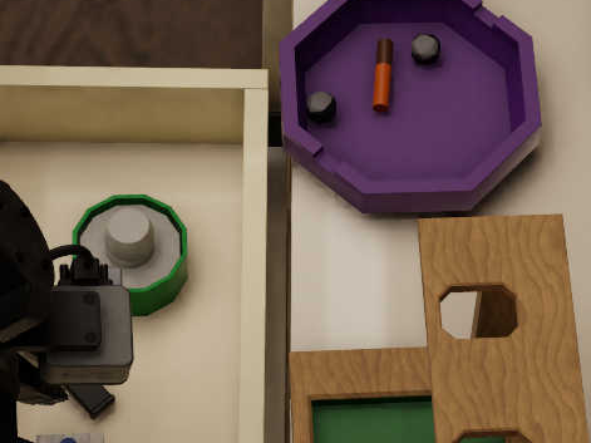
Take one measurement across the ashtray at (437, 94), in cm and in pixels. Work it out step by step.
True span ≈ 13.9 cm
Opposite edges: (279, 99), (537, 91)
Span in pixels = √((537 - 279)² + (99 - 91)²) = 258 px
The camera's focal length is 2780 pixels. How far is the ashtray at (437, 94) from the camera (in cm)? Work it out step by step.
Distance = focal length × true span / span in pixels = 2780 × 13.9 / 258 = 149.8 cm
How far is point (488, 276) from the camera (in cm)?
130.3
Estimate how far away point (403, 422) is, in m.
1.410
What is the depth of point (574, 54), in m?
1.550
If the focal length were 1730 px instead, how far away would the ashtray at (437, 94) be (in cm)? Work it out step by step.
Distance = focal length × true span / span in pixels = 1730 × 13.9 / 258 = 93.2 cm
